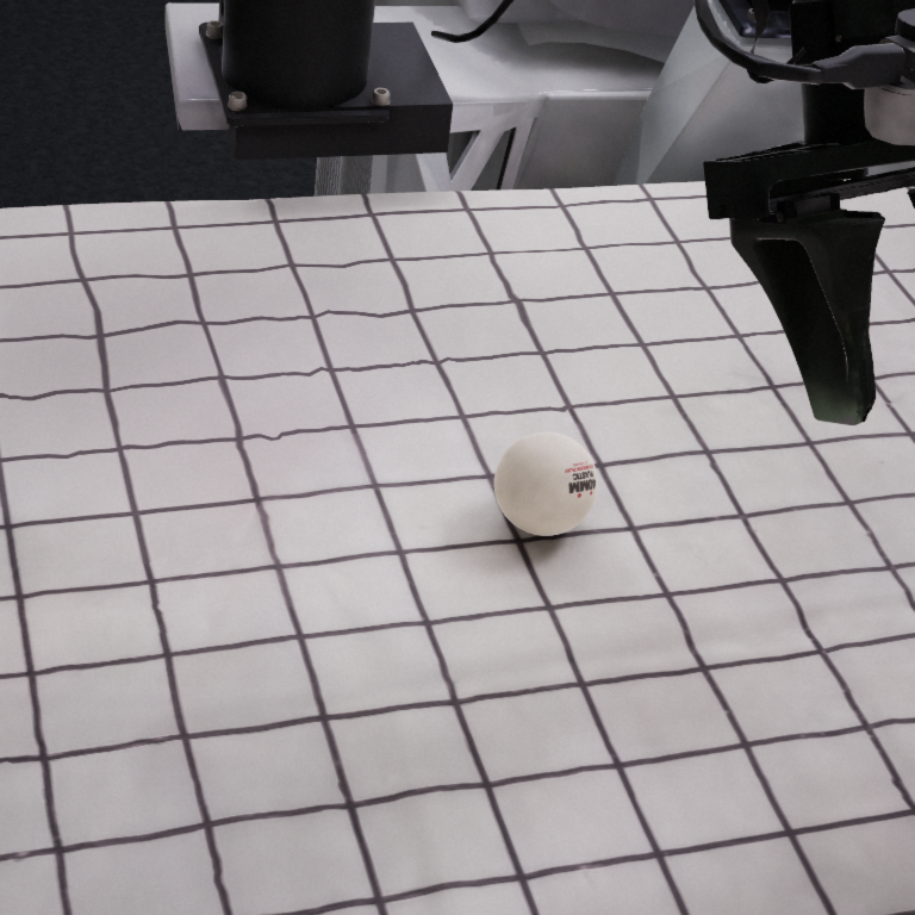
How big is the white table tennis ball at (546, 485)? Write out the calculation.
True span ~ 4.0 cm
Edge pixels: (546, 432), (546, 535)
Span in pixels = 535 - 432 = 103 px
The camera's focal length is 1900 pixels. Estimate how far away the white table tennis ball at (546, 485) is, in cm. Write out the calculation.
Depth = focal length * true span / span in pixels = 1900 * 4.0 / 103 = 73.8 cm
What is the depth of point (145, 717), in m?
0.648
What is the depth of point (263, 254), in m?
0.878
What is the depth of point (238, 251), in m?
0.878
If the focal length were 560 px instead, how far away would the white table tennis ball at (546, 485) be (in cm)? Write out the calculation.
Depth = focal length * true span / span in pixels = 560 * 4.0 / 103 = 21.7 cm
